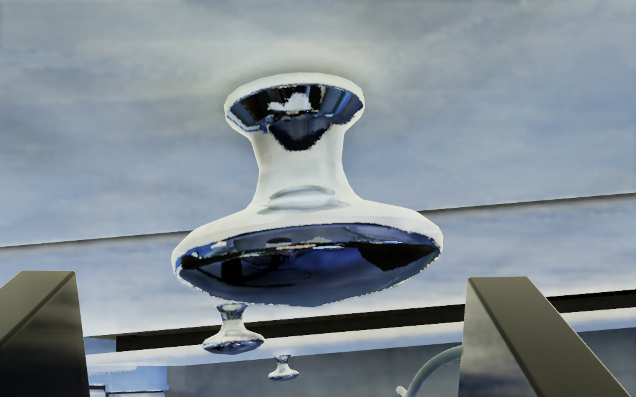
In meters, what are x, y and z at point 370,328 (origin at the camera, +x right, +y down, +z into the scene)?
(0.042, 0.104, 0.458)

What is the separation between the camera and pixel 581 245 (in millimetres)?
203

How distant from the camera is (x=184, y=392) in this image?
2.667 feet

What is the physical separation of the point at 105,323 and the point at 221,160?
0.914 feet

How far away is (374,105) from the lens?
0.079 metres

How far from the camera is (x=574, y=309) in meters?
0.460

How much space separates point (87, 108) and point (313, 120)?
2.9 cm

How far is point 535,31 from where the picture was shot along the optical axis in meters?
0.063

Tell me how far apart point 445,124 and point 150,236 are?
3.44 inches

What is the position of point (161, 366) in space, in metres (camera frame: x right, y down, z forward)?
(-0.202, 0.218, 0.736)

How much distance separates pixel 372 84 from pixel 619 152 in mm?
62

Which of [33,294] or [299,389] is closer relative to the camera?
[33,294]

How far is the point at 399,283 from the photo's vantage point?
0.217ft

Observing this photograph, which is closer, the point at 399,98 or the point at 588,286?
the point at 399,98

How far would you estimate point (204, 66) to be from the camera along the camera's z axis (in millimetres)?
64

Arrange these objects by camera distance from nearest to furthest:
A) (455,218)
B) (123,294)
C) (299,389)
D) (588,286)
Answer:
(455,218)
(123,294)
(588,286)
(299,389)

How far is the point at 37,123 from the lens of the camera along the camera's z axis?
7.5cm
